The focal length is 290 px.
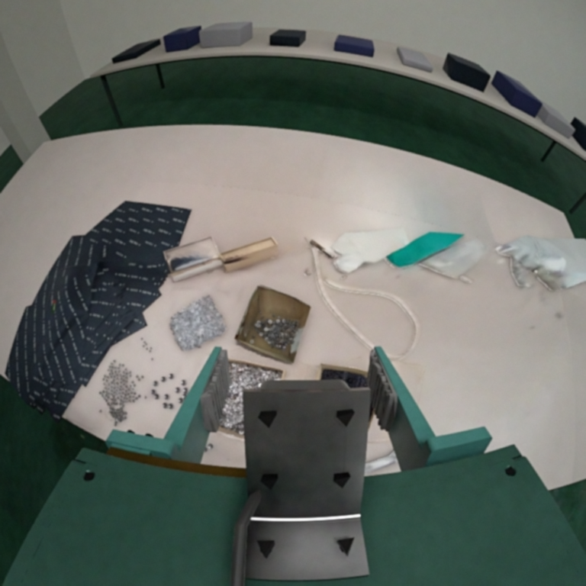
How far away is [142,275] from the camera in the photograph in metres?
0.712

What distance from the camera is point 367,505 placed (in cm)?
5.8

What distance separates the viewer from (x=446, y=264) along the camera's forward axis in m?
0.754

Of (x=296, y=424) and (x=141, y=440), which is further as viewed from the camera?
(x=141, y=440)

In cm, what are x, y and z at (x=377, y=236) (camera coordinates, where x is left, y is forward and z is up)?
(-24.2, 78.5, 16.3)

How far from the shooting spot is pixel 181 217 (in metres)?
0.809

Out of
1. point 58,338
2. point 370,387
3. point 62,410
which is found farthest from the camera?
point 58,338

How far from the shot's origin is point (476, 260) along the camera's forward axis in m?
0.778

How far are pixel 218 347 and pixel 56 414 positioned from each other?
75.1 centimetres

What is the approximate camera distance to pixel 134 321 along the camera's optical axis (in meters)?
0.656

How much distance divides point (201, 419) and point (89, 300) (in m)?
0.757

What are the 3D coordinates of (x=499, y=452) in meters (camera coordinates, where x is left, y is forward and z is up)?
(-0.068, 0.066, -0.052)

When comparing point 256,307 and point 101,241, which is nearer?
point 256,307

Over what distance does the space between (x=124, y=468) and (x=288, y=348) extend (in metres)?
0.582

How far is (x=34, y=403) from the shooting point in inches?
20.84

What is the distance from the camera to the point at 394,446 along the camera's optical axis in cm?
11.1

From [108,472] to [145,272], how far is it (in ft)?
2.468
